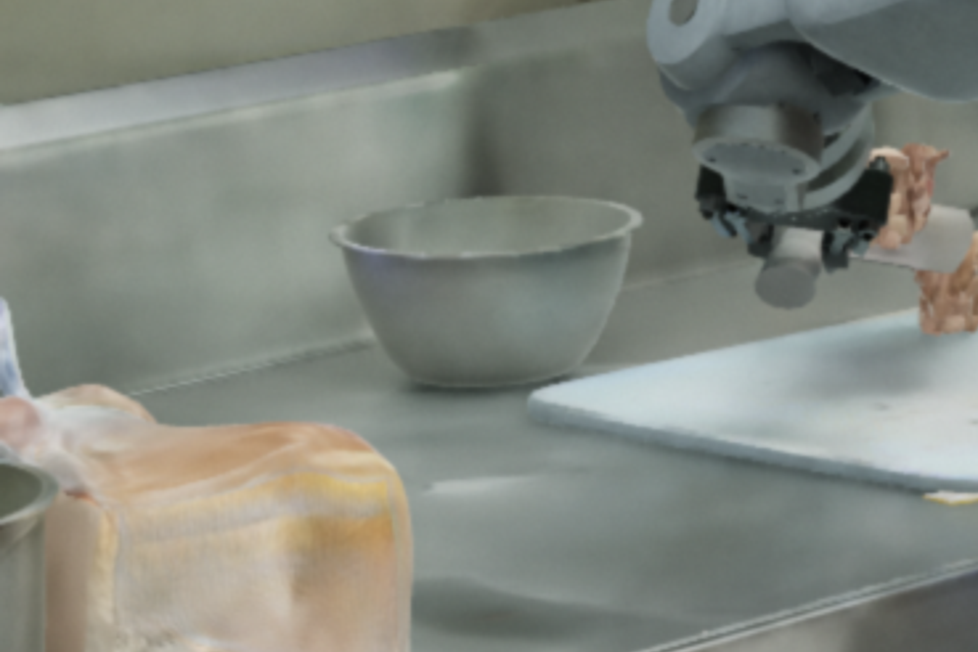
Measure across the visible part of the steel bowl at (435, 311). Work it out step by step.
True size ~ 13.9 cm
Edges: (355, 291), (617, 291)
Apparent size = 617 - 355 = 262 px
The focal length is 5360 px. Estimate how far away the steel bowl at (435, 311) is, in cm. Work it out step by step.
Distance = focal length * true size / apparent size = 5360 * 13.9 / 262 = 284.4 cm
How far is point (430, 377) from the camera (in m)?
2.841
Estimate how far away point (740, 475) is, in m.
2.584
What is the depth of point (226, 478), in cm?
211.4
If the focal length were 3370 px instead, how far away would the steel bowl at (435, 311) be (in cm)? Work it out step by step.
Distance = focal length * true size / apparent size = 3370 * 13.9 / 262 = 178.8 cm
